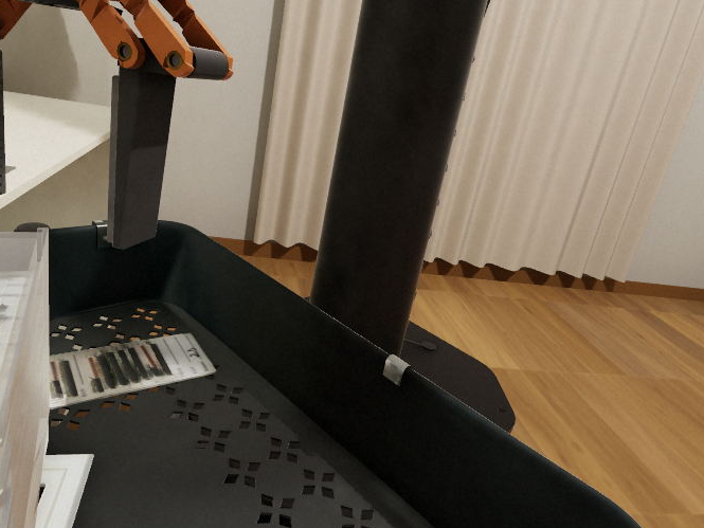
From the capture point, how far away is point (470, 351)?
5.924 feet

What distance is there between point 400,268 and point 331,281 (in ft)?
0.323

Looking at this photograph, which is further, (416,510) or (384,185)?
(384,185)

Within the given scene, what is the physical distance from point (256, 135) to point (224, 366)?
1801 millimetres

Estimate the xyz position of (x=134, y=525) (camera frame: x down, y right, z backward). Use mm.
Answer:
(115, -96, -229)

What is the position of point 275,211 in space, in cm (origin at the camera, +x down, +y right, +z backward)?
(-22.8, -32.4, -212.7)

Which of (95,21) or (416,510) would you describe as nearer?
(95,21)

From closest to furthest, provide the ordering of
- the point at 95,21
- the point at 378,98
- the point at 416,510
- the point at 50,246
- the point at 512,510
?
the point at 95,21 < the point at 512,510 < the point at 416,510 < the point at 50,246 < the point at 378,98

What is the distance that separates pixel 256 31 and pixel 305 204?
0.712 meters

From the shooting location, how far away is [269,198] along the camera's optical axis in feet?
6.718

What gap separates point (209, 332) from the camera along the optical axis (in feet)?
1.249

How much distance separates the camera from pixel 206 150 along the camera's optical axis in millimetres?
2007

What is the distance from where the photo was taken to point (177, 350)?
350 mm

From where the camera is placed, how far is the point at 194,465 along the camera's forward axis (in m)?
0.266

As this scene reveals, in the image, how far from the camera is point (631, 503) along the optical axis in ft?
4.190

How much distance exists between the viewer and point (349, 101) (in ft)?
2.122

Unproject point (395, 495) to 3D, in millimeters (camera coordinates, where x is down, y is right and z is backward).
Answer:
(120, 22, -274)

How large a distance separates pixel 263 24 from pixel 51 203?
112.5 cm

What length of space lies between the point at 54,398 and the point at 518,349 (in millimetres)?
1793

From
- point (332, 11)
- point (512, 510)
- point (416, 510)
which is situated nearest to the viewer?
point (512, 510)

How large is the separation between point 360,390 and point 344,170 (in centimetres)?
42.5

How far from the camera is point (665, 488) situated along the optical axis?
135.1 centimetres

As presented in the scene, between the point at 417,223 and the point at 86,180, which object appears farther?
the point at 86,180
